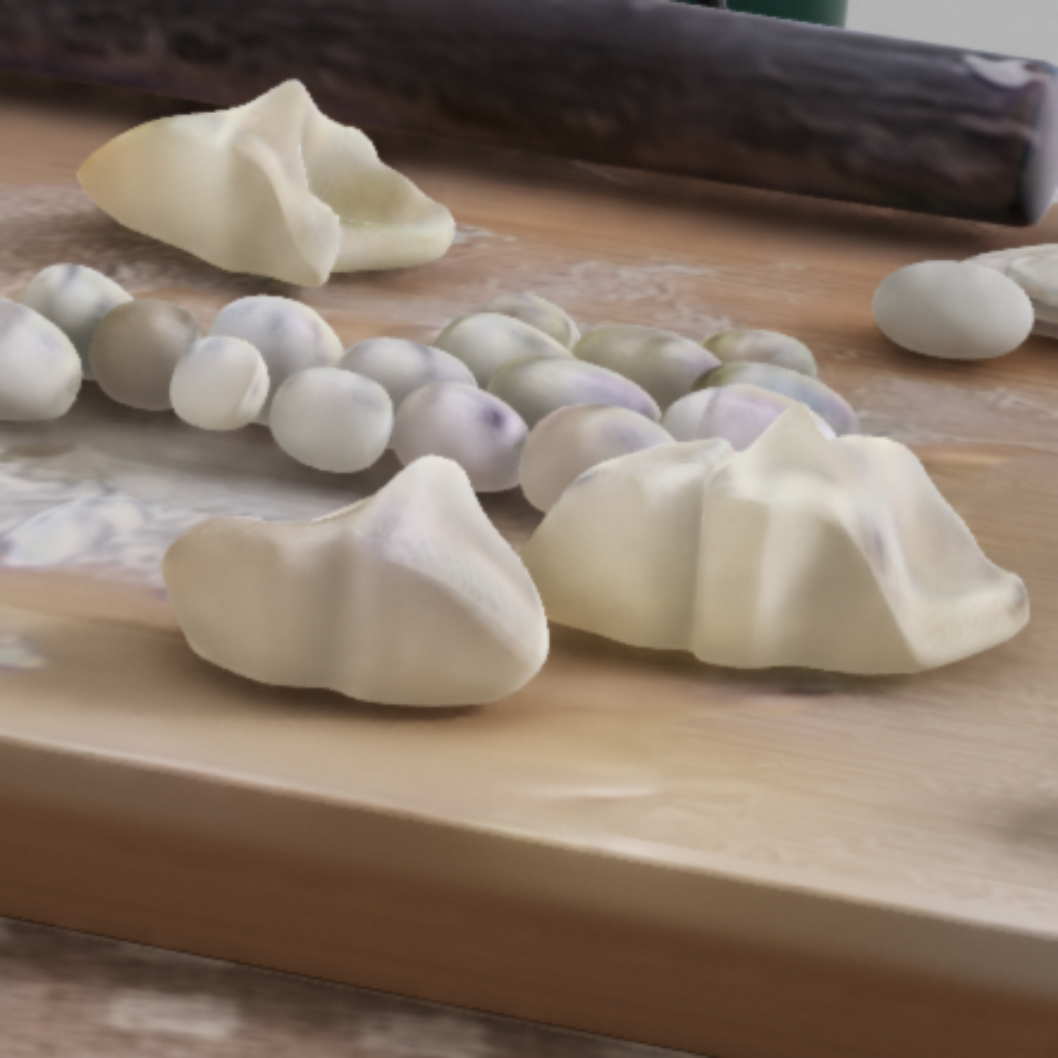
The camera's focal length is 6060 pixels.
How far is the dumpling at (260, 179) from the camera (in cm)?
80.8
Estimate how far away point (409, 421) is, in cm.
71.5
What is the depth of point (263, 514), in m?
0.707
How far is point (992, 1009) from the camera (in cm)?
59.9
